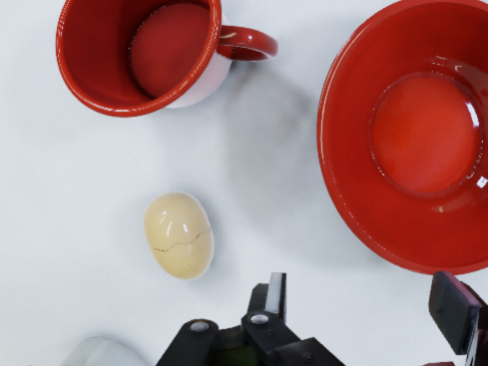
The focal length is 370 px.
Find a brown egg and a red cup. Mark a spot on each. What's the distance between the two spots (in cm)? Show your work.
Brown egg: at (175, 212), depth: about 22.1 cm
Red cup: at (167, 1), depth: about 21.5 cm
Offset across the image: about 14.7 cm
Depth offset = 22.1 - 21.5 = 0.6 cm
Total distance = sqrt(offset across the image^2 + depth offset^2) = sqrt(14.7^2 + 0.6^2) = 14.7 cm
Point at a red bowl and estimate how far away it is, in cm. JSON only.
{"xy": [467, 192], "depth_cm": 23.5}
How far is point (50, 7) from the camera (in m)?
0.222
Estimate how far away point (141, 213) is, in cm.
26.4
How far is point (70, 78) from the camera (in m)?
0.160
